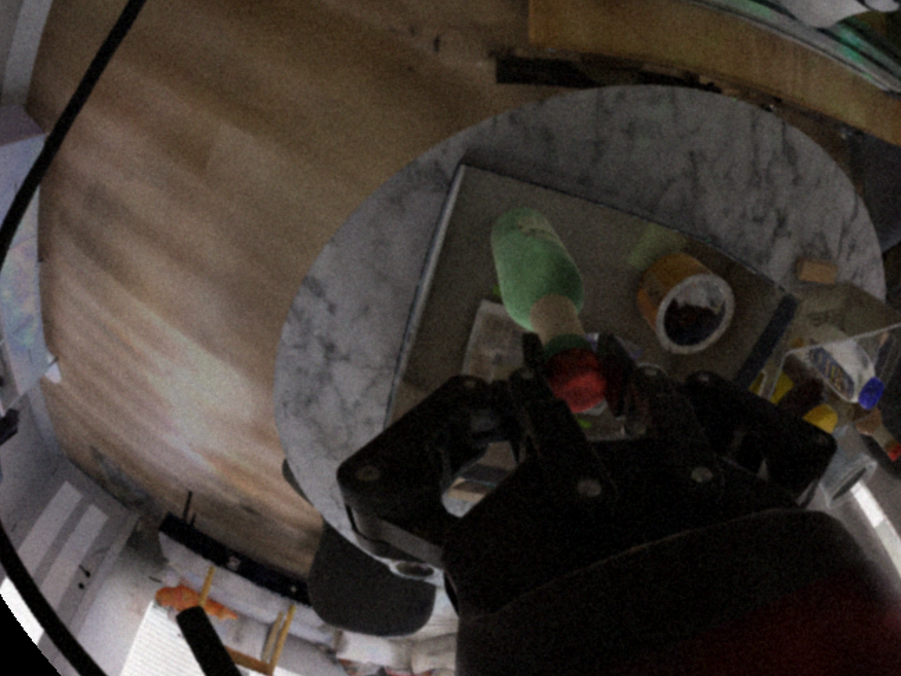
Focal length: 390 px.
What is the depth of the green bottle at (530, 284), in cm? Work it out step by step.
Physical size ≈ 4.6 cm
Endpoints: (501, 292), (579, 273)
Size in pixels = √((579 - 501)² + (292 - 273)²) = 80 px
Distance from the camera = focal length · physical size / size in pixels = 390 · 4.6 / 80 = 22.4 cm
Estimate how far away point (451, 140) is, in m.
0.322
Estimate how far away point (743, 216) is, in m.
0.345
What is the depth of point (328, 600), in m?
0.900
